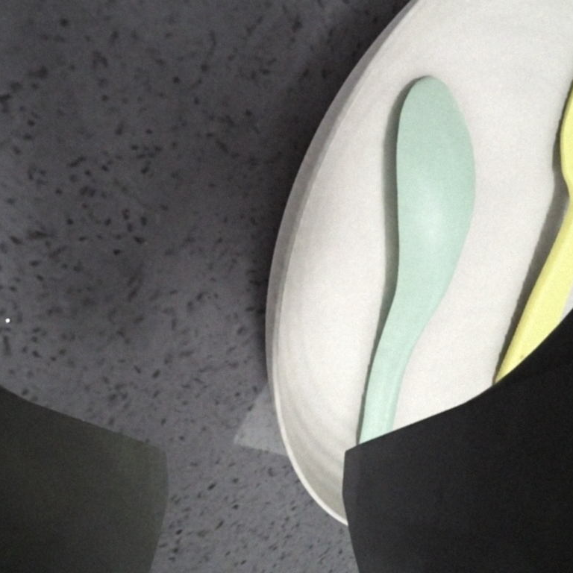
Is the robot's tool lined up with the surface at x=166, y=45, allowing 1.5 inches of error? (Y/N) N.
left or right of the gripper, the surface at x=342, y=557? Right.
How much do the fingers need to go left or right to get in line with the surface at x=380, y=300? No need to be exact. Right: 2 inches.
Estimate how far the pale green spoon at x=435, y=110 sits to the left or right of the gripper tips. No need to be exact. Right: 2 inches.
how far ahead along the gripper direction is the pale green spoon
No need to be exact. ~3 inches.
how far do I still have to push forward to be even with the surface at x=380, y=300
No need to be exact. ~3 inches.
What's the forward offset of the surface at x=166, y=45 from the fingertips along the tool axis? No need to be exact. ~2 inches.
